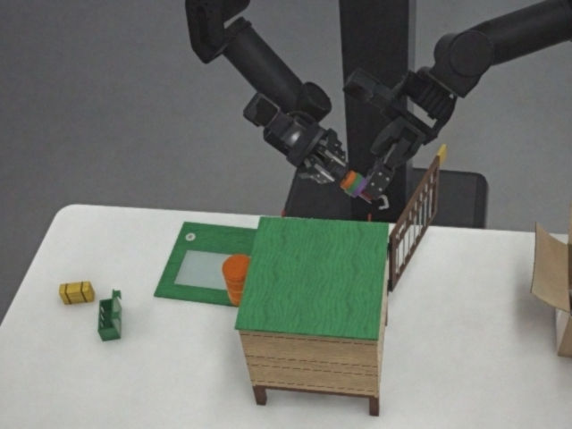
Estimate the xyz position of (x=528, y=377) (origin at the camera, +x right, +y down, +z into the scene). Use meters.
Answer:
(0.362, 0.244, 1.173)

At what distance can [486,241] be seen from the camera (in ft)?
4.461

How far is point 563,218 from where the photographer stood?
2441mm

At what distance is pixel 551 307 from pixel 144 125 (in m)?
2.006

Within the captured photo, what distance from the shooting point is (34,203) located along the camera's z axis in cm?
270.8

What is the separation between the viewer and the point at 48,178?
9.160 ft

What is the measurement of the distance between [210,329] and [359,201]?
0.882 m

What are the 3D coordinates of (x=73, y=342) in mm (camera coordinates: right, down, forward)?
(-351, 212, 1298)

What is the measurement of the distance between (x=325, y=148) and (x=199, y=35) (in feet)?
1.165

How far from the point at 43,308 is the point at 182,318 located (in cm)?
25.0

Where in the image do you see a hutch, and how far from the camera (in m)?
[315,268], 1.077 m

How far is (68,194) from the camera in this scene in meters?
2.724

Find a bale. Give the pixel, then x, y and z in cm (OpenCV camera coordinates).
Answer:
(67, 296), at (-37.1, 13.9, 133.4)

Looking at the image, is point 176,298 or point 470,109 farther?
point 470,109

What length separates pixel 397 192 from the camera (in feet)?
6.647

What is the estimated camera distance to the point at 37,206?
269.4 centimetres

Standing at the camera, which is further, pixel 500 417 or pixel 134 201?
pixel 134 201

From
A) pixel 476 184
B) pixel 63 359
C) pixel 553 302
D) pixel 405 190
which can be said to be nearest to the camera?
pixel 553 302

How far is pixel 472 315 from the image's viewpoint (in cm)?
125.8

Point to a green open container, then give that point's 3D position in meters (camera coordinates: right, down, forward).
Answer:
(112, 331), at (-0.282, 0.189, 1.275)
